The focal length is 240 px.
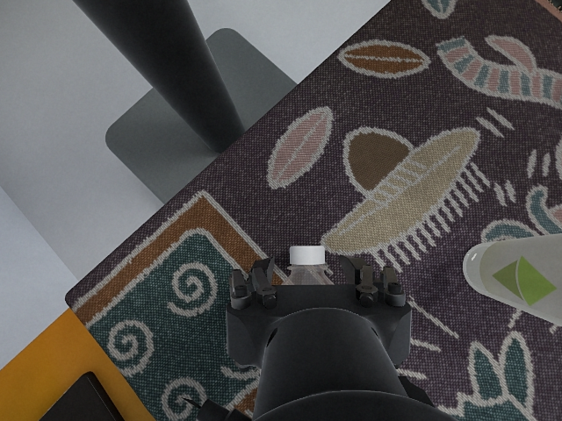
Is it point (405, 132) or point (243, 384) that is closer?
point (243, 384)

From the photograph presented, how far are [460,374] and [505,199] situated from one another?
194mm

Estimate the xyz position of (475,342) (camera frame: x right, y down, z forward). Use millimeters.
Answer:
(204, 138, 234)

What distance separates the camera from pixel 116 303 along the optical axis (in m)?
0.263

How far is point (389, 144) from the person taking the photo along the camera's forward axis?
10.50 inches

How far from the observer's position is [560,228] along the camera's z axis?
243 mm

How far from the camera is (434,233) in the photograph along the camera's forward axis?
25.2 centimetres

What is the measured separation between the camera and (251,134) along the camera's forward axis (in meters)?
0.279

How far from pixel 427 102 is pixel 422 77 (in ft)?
0.104

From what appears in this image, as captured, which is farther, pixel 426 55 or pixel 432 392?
pixel 426 55

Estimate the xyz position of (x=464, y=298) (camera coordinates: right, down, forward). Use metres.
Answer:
(0.198, 0.095, 0.241)

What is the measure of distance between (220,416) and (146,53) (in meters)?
0.438

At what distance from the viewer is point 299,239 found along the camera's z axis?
0.851 ft

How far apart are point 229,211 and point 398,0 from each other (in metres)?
0.337

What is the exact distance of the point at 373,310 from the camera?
0.365ft

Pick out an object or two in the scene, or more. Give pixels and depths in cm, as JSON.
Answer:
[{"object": "translucent container", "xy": [536, 268], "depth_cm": 15.7}]

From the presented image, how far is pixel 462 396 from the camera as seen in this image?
227 millimetres
